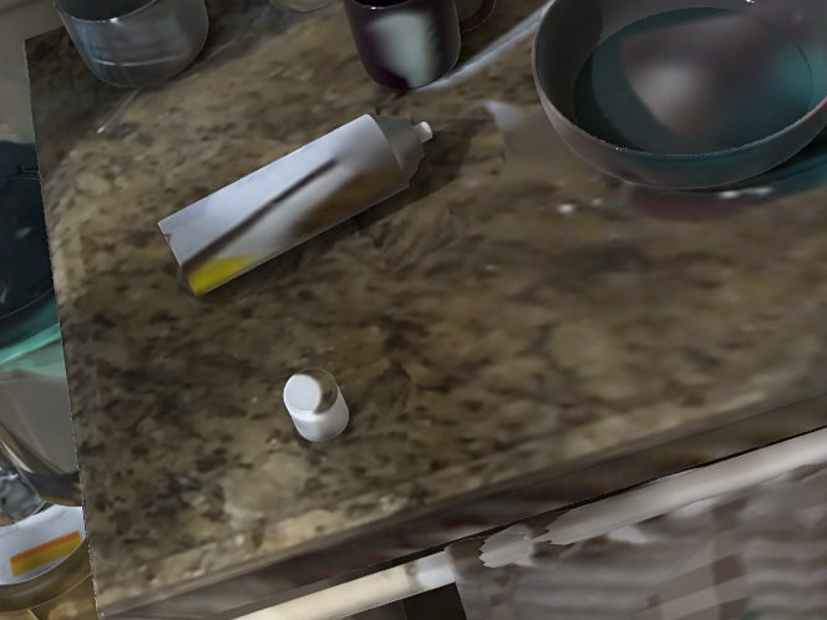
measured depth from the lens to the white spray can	35.8 in
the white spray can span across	2.3 in
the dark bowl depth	36.7 in
